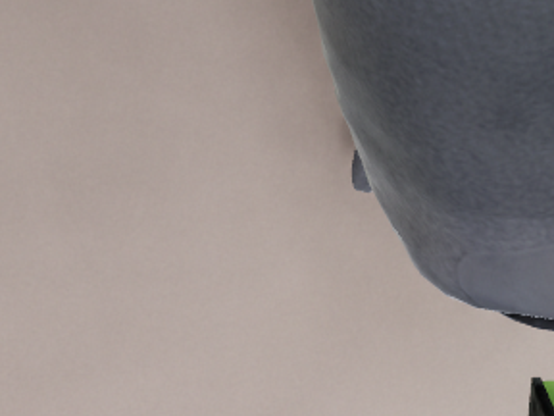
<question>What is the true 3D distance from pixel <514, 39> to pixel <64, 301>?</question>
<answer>15.7 centimeters</answer>
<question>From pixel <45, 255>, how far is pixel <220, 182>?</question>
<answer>4.5 centimeters</answer>
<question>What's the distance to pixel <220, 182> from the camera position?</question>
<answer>34.2 centimeters</answer>
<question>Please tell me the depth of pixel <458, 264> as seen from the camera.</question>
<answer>28.2 centimeters</answer>
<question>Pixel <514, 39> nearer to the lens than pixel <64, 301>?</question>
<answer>Yep</answer>
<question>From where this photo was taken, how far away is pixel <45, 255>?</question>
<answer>34.5 centimeters</answer>
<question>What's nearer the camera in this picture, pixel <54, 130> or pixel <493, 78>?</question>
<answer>Pixel <493, 78></answer>
